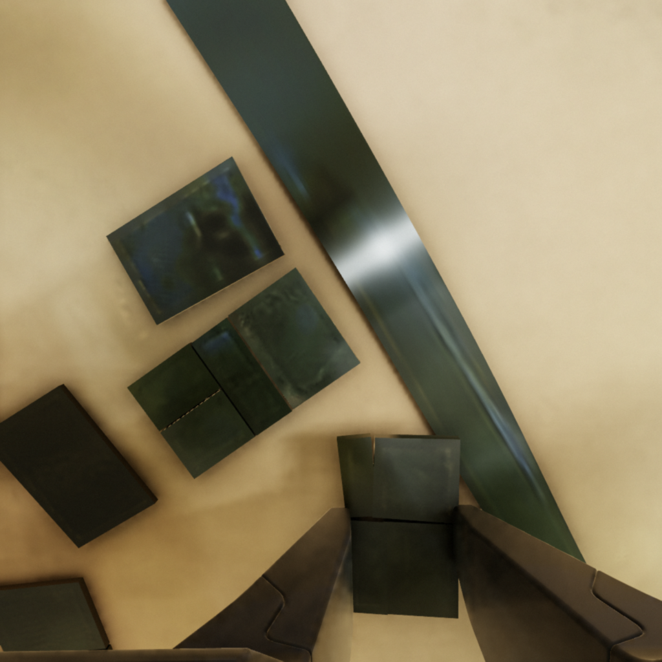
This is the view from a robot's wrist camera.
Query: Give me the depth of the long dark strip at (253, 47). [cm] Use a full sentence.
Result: From the viewpoint of this photo, the long dark strip at (253, 47) is 11.1cm away.
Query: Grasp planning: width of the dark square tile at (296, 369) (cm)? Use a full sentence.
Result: Side to side, the width of the dark square tile at (296, 369) is about 2.1cm.
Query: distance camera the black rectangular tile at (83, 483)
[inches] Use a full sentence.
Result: The black rectangular tile at (83, 483) has a depth from the camera of 4.9in.
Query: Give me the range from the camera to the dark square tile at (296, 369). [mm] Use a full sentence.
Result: From where the picture was taken, the dark square tile at (296, 369) is about 120mm away.
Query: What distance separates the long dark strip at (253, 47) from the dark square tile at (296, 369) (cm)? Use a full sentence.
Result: The Euclidean distance from the long dark strip at (253, 47) to the dark square tile at (296, 369) measures 7.6cm.
